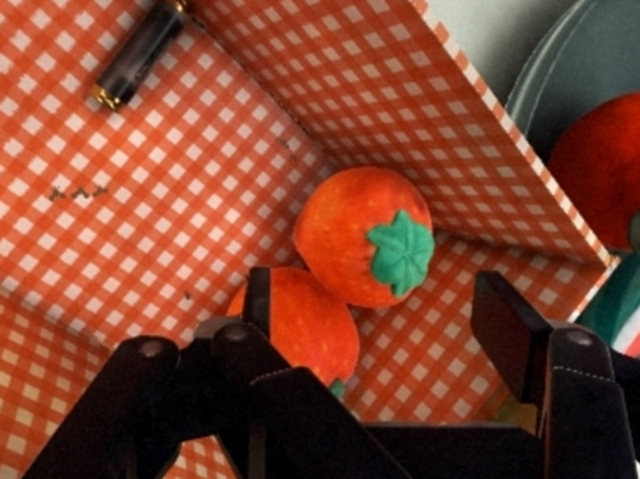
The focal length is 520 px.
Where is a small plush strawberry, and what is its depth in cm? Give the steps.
Location: (376, 227)
Endpoints: (319, 186), (418, 285)
Apparent size = √((418 - 319)² + (285 - 186)²) = 140 px
Physical size ≈ 5.6 cm
Distance from the camera = focal length × physical size / apparent size = 520 × 5.6 / 140 = 20.8 cm
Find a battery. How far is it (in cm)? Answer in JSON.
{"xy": [160, 30], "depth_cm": 19.1}
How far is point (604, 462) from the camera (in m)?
0.08
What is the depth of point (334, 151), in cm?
23.3
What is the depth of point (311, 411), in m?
0.09
